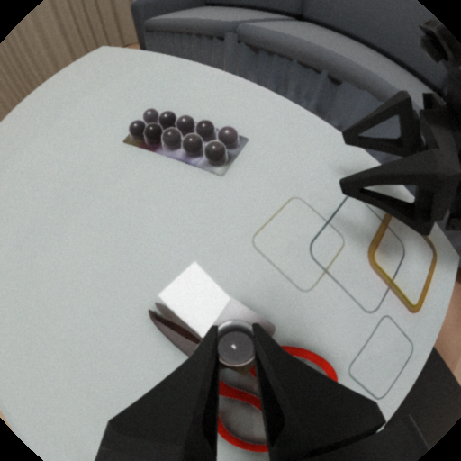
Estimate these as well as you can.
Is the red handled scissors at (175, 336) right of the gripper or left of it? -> Left.
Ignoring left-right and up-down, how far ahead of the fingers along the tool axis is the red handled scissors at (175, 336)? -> ~0.032m.
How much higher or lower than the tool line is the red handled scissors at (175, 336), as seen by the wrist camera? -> 0.038m down.
